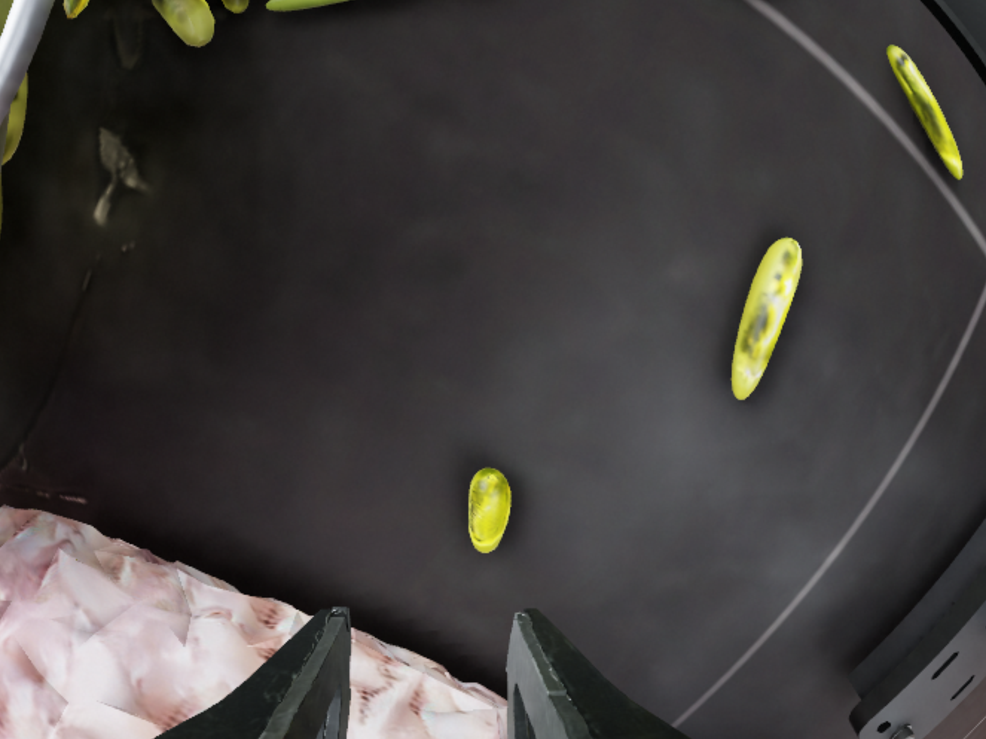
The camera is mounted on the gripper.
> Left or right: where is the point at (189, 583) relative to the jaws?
left
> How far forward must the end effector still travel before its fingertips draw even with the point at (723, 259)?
62 mm
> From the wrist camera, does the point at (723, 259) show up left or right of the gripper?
right
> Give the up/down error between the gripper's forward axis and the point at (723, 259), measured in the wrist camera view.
65 mm up
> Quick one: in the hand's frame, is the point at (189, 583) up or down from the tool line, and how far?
24 mm down
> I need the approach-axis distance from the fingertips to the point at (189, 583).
38 mm
